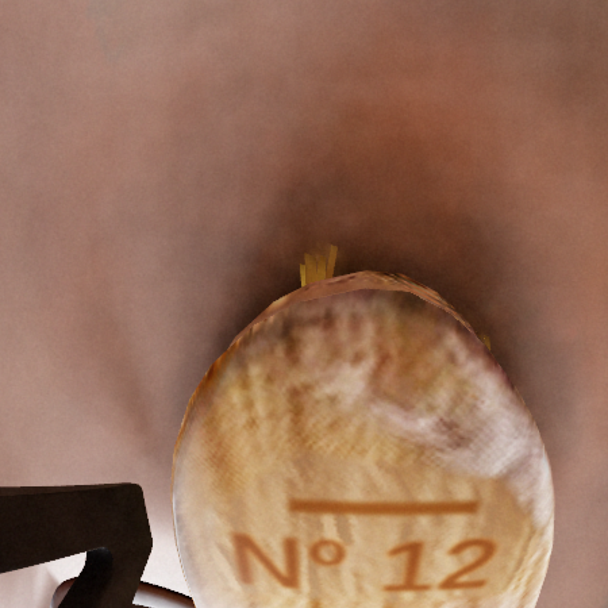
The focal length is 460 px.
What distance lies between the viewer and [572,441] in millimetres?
78

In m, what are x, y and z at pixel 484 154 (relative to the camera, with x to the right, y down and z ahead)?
(0.027, -0.023, 0.064)

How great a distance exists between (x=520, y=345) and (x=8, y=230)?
0.316 ft

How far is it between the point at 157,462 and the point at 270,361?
0.187 ft

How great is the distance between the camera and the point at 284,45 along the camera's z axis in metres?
0.06

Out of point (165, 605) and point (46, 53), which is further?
point (165, 605)

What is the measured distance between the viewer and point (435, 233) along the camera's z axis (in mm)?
69

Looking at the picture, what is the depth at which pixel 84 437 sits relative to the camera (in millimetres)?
89

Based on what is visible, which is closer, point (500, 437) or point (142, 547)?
point (500, 437)

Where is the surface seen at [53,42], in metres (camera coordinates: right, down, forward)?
(-0.046, -0.045, 0.064)

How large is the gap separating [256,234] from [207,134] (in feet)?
0.06

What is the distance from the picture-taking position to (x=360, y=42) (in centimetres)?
6.1

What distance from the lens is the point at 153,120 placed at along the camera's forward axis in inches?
2.66

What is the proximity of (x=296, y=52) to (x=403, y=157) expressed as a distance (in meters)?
0.02

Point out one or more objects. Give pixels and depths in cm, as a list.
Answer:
- wooden oval scrub brush (319, 512): 5.4 cm

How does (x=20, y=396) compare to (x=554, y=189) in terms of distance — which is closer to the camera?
(x=554, y=189)

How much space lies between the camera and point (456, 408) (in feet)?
0.15

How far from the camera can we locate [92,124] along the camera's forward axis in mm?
68
